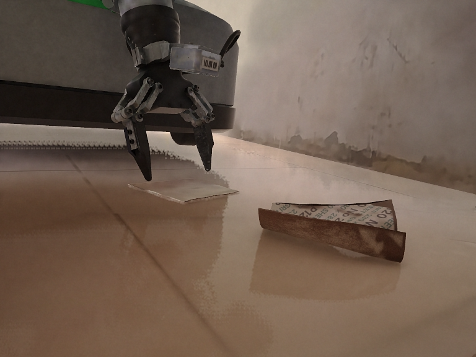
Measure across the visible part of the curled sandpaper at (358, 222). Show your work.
Actual size ≈ 11.4 cm
Opposite edges: (279, 202), (405, 234)
Apparent size = √((405 - 279)² + (234 - 202)²) = 130 px
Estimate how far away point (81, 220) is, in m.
0.269
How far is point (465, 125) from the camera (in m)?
0.570
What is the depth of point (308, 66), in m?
0.881
